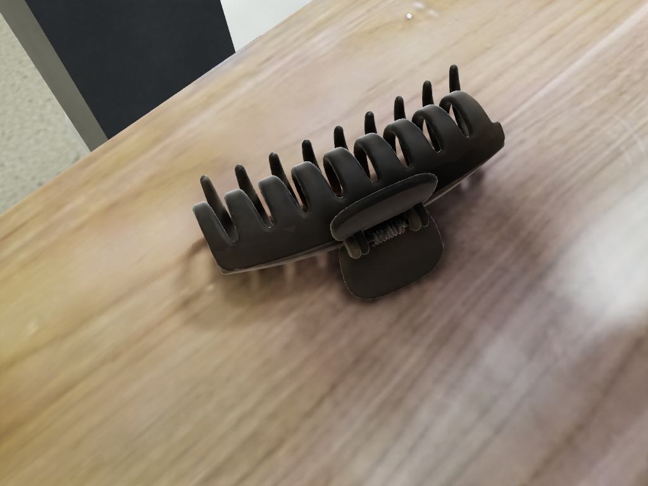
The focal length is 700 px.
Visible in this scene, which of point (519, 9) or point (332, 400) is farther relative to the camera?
point (519, 9)

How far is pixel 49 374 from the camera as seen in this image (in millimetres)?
242

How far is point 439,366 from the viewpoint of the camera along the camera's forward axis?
0.750 ft

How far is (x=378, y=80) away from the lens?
11.51 inches

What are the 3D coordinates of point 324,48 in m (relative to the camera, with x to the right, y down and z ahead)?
(0.000, -0.085, 0.305)

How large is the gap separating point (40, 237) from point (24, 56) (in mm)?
1475

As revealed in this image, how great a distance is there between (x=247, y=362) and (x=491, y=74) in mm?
153

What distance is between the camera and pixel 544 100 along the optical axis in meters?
0.278

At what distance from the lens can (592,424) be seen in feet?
0.704

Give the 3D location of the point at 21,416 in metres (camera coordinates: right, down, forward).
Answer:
(-0.102, 0.058, 0.235)

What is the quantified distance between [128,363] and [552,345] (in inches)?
5.61

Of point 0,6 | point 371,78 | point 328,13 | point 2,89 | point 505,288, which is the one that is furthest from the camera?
point 2,89

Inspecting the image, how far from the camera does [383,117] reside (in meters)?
0.282

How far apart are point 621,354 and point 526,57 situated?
0.429 ft

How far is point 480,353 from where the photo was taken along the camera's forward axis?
229 mm

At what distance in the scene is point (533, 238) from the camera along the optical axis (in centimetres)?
24.8

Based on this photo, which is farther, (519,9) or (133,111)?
(133,111)

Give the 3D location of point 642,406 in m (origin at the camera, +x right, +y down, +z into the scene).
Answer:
(0.098, 0.050, 0.216)

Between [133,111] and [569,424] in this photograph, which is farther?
[133,111]

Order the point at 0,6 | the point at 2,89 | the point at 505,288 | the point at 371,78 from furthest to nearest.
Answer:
the point at 2,89 → the point at 0,6 → the point at 371,78 → the point at 505,288

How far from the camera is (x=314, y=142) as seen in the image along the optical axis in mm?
280

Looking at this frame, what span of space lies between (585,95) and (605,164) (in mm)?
34

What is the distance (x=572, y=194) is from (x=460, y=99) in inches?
2.16
